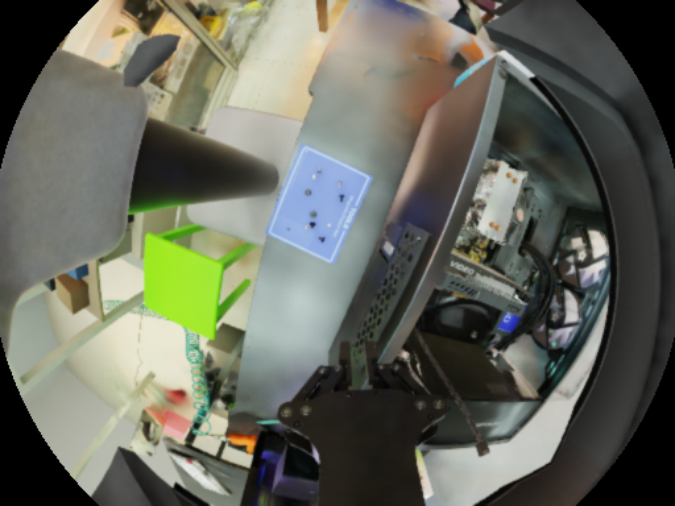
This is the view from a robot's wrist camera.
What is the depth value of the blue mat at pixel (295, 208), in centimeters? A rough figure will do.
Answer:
34
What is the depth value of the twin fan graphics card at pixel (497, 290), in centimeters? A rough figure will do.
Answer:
23
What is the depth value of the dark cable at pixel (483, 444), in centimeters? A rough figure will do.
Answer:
13
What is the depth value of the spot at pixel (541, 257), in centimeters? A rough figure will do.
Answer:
31
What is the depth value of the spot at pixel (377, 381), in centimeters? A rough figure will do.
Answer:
13
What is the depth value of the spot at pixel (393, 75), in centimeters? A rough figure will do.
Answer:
29
